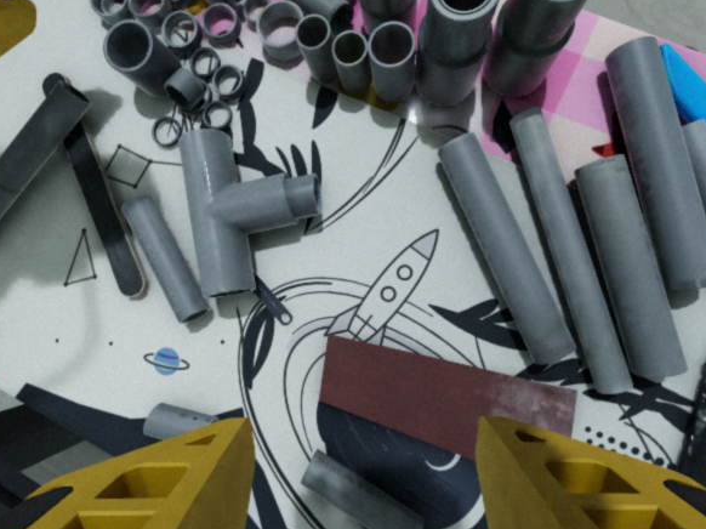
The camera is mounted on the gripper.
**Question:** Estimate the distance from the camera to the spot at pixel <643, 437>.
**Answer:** Looks like 239 mm.

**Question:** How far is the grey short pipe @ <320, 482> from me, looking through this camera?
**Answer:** Looks like 241 mm.

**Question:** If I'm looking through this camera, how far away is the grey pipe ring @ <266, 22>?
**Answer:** Its depth is about 279 mm.

